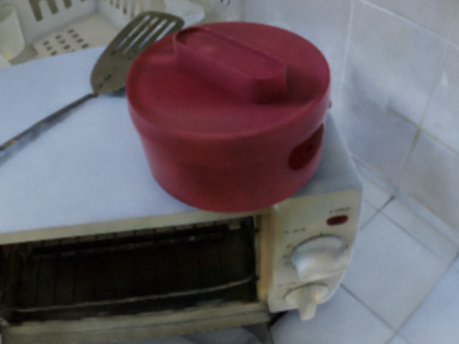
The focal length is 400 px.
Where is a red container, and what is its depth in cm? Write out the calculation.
Position in the image: (261, 89)
Opposite edges: (130, 117), (325, 117)
Size in pixels = 325 - 130 = 195 px
True size ≈ 10.4 cm
Depth = focal length * true size / size in pixels = 400 * 10.4 / 195 = 21.3 cm
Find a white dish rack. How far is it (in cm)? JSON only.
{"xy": [93, 21], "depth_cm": 78.3}
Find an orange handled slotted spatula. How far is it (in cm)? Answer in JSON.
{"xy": [107, 65], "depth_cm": 31.9}
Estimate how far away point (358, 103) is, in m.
0.460
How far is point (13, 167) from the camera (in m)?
0.259
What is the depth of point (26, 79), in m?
0.333
